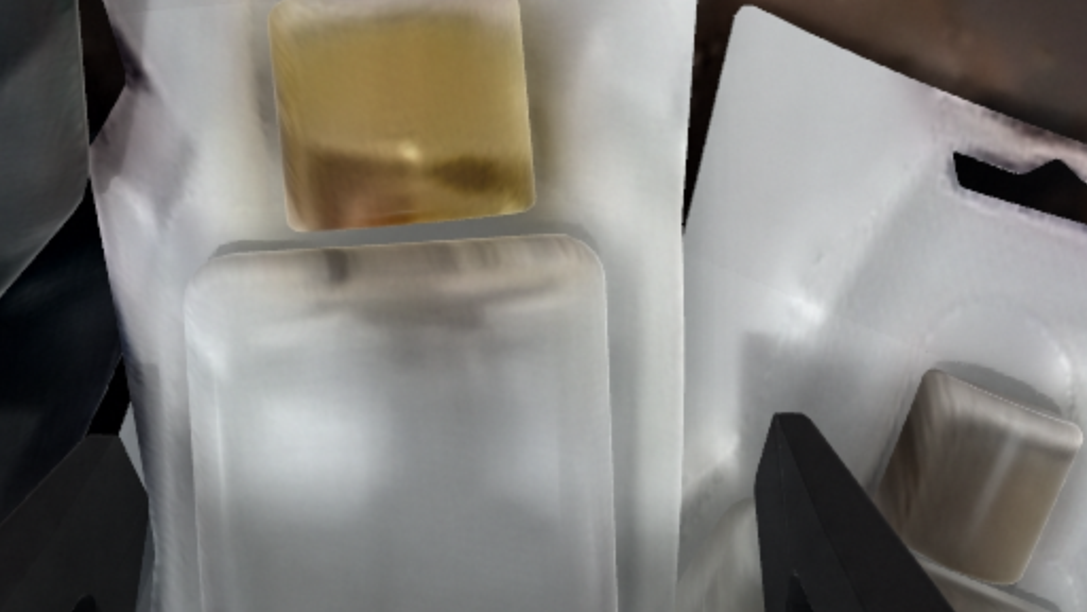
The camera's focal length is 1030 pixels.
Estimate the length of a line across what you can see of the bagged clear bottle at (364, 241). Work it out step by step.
Actual span: about 6.6 cm
Edge pixels: (101, 241), (681, 241)
Span in the image = 681 - 101 = 580 px
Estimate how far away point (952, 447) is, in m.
0.11
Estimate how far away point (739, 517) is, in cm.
11.7
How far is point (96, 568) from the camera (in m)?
0.10
